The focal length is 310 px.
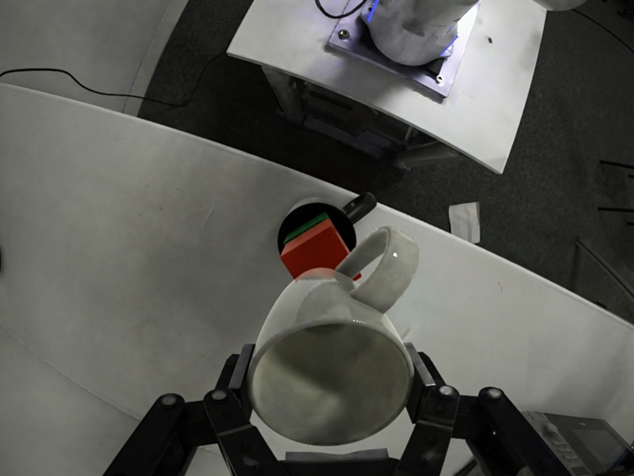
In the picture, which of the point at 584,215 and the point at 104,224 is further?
the point at 584,215

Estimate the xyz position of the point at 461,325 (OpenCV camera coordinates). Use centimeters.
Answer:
(23.5, 14.3, 45.7)

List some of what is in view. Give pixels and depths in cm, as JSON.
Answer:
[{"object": "napkin", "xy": [460, 221], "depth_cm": 131.3}, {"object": "green block", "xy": [319, 218], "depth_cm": 30.7}, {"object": "grey metal bar", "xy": [605, 265], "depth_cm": 106.4}, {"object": "white mug", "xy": [327, 379], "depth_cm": 17.0}]

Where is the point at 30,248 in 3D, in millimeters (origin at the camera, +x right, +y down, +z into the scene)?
(-575, 21, 438)

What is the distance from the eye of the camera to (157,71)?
3.909 ft

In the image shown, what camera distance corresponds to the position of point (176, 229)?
42.9 cm

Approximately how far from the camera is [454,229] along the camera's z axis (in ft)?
4.33

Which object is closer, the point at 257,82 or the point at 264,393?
the point at 264,393

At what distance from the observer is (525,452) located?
0.206 ft

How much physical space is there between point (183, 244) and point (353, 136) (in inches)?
33.40

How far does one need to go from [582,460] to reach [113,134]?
101.2cm

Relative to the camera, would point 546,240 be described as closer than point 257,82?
No

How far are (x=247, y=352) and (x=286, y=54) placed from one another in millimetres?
548

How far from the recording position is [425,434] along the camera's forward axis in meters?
0.07

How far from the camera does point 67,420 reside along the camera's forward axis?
0.40 m

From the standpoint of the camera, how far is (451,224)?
4.308 feet

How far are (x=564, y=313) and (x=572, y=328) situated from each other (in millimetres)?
57

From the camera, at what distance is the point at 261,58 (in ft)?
1.68
